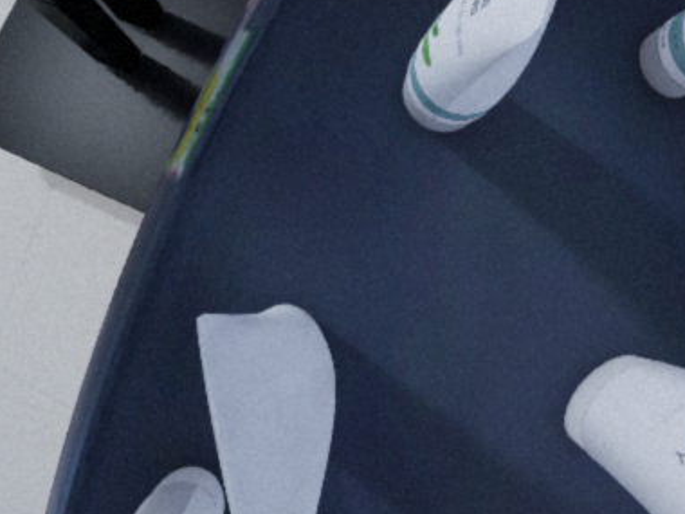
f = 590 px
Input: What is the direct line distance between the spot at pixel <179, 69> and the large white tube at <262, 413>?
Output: 1067 mm.
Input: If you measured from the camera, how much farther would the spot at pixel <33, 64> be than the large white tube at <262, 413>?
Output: 937 mm.
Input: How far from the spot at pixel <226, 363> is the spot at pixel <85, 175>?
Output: 1082 mm.
